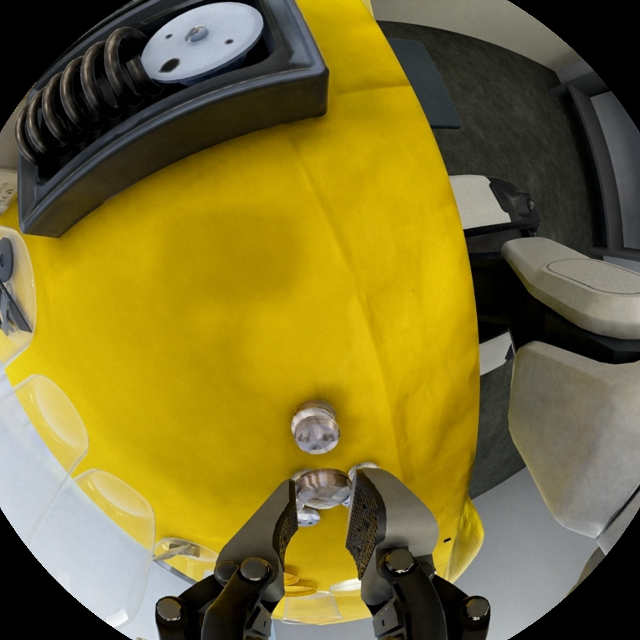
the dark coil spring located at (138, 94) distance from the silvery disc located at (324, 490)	0.222 m
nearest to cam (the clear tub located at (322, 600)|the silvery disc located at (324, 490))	the silvery disc
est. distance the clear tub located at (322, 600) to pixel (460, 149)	1.448 m
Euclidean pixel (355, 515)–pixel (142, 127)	0.178 m
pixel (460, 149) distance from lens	0.804 m
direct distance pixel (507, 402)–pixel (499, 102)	1.688 m
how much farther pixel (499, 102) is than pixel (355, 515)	0.655 m
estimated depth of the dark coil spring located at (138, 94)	0.074 m
